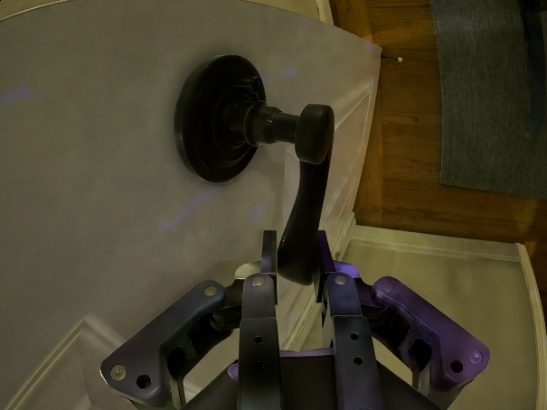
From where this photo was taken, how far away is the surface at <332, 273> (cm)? 9.9 cm or so.
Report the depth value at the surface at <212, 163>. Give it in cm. The surface at <212, 163> sits about 10.8 cm away.
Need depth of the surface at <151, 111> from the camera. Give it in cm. 7.5 cm, roughly.
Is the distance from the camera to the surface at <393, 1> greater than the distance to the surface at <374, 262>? no
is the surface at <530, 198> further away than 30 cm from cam yes
